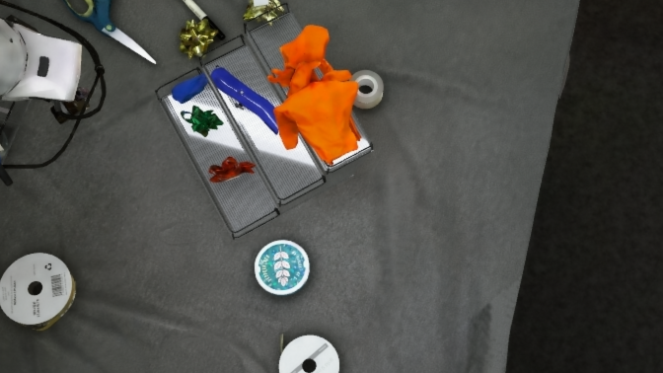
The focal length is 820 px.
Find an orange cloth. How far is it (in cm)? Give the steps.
Position in the image: (324, 111)
Opposite edges: (303, 28), (327, 163)
Span in pixels = sqrt((327 - 303)**2 + (163 - 28)**2) = 137 px
Real span ~ 20.3 cm
Depth = focal length * real span / span in pixels = 820 * 20.3 / 137 = 121.5 cm
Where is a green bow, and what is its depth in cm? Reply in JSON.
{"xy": [198, 122], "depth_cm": 117.6}
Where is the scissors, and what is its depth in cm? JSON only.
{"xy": [101, 17], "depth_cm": 128.1}
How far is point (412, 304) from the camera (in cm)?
117.6
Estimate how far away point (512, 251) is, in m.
1.206
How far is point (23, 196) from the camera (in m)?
1.196
